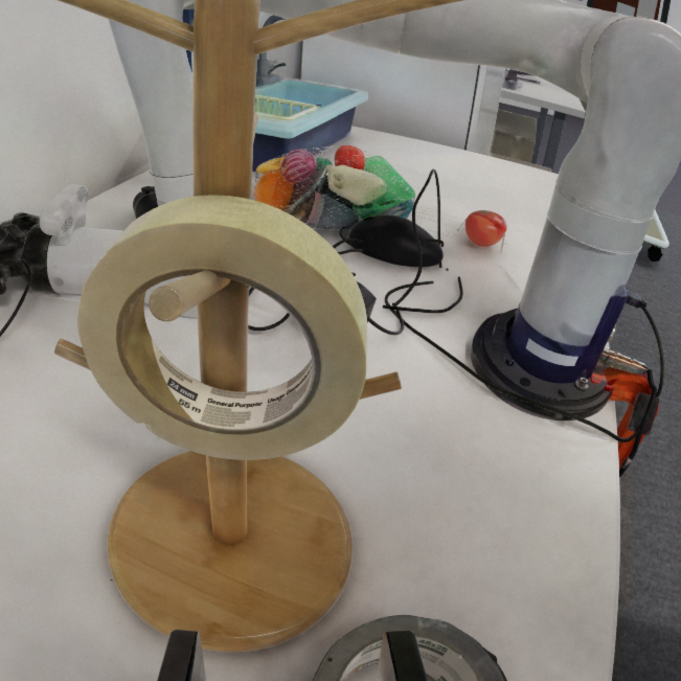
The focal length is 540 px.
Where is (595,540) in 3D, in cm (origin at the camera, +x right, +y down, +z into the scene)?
(20.0, 16.0, 37.3)

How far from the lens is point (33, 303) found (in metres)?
0.526

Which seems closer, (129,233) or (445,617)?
(129,233)

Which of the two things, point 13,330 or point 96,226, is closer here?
point 13,330

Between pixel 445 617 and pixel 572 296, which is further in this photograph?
pixel 572 296

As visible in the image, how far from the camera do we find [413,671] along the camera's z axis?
0.100 metres

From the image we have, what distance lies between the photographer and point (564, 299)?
1.457ft

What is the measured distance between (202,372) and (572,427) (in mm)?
371

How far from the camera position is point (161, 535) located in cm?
32.8

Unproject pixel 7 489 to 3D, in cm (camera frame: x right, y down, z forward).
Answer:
(-24.7, 11.9, 34.3)

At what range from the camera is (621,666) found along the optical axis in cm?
92.8

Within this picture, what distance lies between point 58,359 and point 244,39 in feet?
1.337

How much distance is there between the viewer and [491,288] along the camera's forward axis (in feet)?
2.177

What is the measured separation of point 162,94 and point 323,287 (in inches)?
12.70

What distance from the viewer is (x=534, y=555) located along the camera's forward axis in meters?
0.361

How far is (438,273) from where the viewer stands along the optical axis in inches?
26.71

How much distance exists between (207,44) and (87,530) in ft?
1.056
